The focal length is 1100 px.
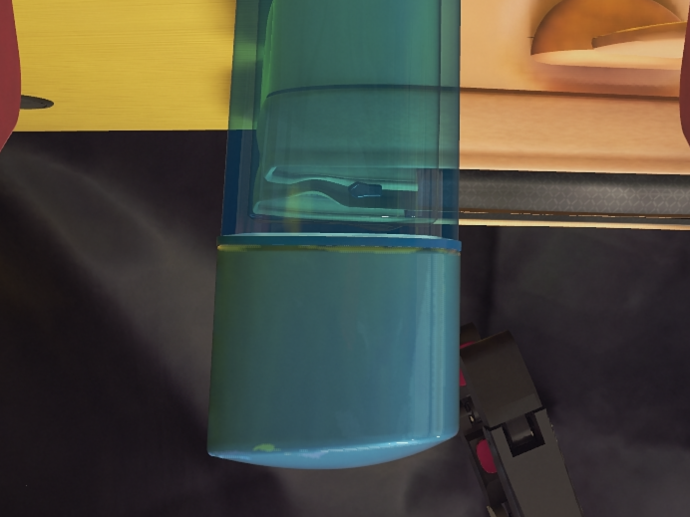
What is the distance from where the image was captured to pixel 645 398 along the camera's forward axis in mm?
1044

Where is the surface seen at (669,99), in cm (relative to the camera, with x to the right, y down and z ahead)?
(8.4, -4.1, 28.1)

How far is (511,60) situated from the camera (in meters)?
0.28

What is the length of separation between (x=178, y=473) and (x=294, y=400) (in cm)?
82.7

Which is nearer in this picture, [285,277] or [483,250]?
[285,277]

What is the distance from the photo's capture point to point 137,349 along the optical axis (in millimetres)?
989

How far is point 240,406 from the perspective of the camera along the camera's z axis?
0.570 ft

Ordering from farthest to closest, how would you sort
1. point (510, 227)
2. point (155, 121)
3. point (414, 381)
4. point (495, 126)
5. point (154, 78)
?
point (510, 227)
point (155, 121)
point (154, 78)
point (495, 126)
point (414, 381)

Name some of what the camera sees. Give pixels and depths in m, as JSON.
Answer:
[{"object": "blue green bottle", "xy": [319, 67], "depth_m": 0.169}]

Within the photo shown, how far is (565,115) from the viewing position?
27.8 cm

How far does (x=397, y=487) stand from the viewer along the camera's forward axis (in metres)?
1.12

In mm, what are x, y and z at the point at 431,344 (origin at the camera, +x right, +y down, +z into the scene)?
(13, 13, 167)

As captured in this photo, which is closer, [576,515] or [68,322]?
[576,515]

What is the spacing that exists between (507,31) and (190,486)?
77.4cm

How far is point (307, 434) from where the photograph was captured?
16.8cm

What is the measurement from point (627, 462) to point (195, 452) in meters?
0.41

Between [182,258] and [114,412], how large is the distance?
0.23 metres

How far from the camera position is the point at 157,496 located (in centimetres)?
91.1
